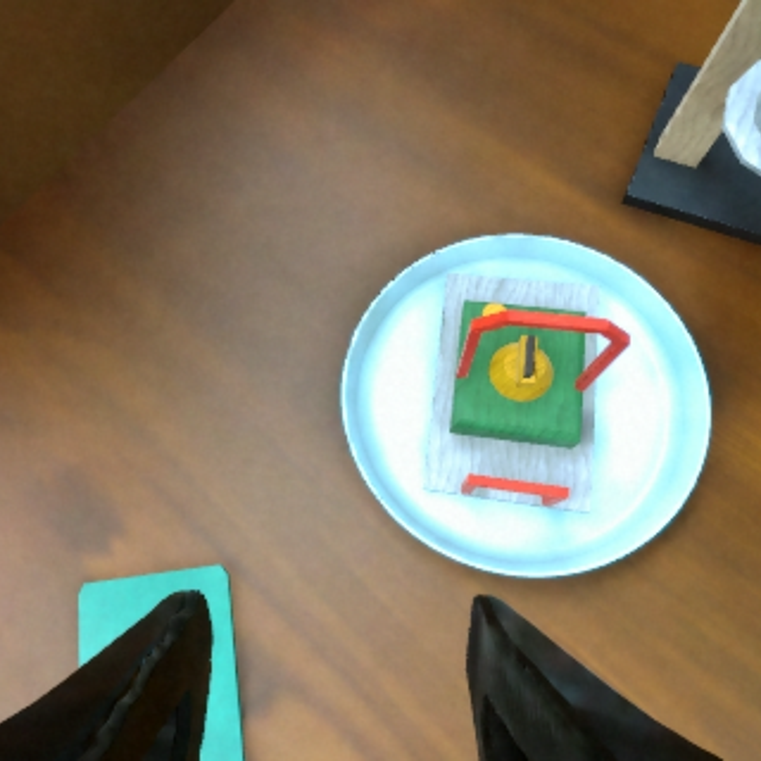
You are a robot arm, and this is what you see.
end effector advance needed to reach the green square block @ (536, 384): 22.5 centimetres
the green square block @ (536, 384) sideways distance from gripper: right: 10.3 centimetres
the light blue plate @ (629, 472) left or right of hand: right
point (645, 536) lateral side relative to the gripper: right
